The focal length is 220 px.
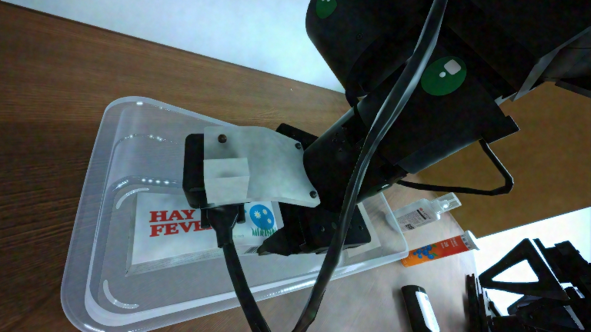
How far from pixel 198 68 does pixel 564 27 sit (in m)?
0.395

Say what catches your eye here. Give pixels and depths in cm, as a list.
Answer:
- orange tube [460, 244]: 38.3 cm
- dark bottle [416, 297]: 36.3 cm
- white spray bottle [405, 220]: 48.3 cm

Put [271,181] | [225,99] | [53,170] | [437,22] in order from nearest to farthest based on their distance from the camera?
[437,22], [271,181], [53,170], [225,99]

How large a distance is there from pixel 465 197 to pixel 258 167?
1109mm

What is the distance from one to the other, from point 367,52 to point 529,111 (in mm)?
1045

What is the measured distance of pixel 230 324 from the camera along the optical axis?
7.58 inches

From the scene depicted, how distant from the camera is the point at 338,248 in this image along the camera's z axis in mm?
54

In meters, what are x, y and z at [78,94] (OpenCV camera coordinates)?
(-0.213, -0.071, 0.213)

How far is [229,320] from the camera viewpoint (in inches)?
7.64

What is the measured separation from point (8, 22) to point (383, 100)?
348mm

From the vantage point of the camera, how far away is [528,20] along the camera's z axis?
0.231ft

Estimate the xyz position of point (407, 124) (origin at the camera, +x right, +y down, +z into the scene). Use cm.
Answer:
(5.5, -2.0, 10.7)

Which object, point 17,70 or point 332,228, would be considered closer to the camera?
point 332,228

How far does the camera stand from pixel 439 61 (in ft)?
0.318

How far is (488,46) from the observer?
0.319 feet

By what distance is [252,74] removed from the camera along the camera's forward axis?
1.509ft

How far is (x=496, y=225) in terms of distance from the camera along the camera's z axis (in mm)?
882

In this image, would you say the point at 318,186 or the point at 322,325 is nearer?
the point at 318,186
